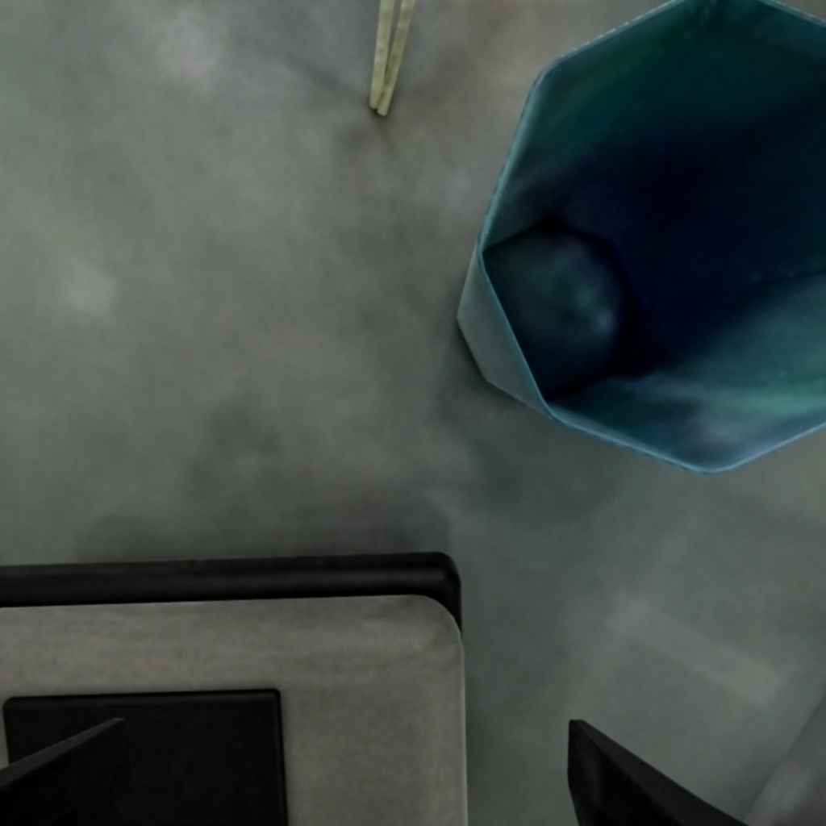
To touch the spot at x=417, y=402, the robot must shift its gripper 0.7 inches to the right, 1.9 inches up and 16.9 inches forward.
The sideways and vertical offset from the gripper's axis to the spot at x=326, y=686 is 2.0 inches to the left and 5.9 inches down.
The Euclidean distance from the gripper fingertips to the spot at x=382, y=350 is 17.4 inches.
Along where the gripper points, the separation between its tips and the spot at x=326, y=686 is 9.0 inches.
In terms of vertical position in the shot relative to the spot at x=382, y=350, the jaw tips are further down.
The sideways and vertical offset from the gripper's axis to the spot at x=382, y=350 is 0.8 inches to the left and 4.2 inches up.
